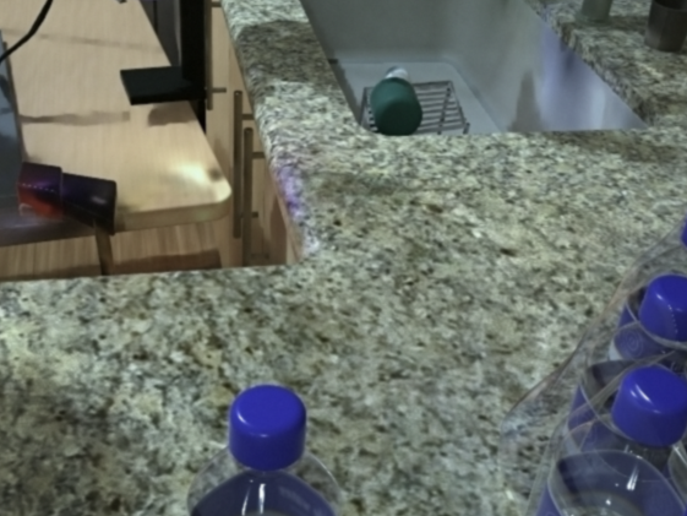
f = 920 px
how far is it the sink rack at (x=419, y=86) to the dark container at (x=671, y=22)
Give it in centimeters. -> 32.6cm
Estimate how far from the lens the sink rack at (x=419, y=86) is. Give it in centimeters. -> 112.1cm
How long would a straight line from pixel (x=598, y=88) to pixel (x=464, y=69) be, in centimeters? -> 46.9cm
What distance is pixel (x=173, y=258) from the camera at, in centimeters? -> 218.8cm
